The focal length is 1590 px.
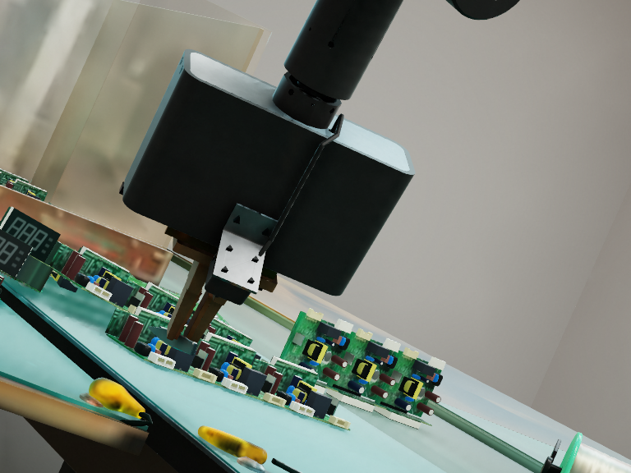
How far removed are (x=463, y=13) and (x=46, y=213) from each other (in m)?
1.07

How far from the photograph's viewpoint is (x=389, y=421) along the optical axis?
163.7 centimetres

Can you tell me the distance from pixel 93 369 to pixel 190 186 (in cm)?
23.4

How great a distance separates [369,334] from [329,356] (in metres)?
0.05

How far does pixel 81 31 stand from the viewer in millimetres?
2312

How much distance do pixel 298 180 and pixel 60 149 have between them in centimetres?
144.2

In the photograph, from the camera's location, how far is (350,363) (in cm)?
161.6

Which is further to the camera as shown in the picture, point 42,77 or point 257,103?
point 42,77

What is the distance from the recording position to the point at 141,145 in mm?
904

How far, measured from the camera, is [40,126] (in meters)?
2.31

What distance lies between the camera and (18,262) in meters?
1.21

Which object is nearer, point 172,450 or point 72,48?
point 172,450

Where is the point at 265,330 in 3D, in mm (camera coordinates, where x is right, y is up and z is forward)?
(-67, -126, 2126)

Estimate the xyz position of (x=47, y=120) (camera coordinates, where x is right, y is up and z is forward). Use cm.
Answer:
(-39.1, 17.0, 231.6)

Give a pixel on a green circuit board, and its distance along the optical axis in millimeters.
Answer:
(311, 338), 1600 millimeters

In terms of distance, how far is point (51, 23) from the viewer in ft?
7.51

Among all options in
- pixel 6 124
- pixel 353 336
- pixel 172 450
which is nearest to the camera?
pixel 172 450

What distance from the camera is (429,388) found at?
170.8cm
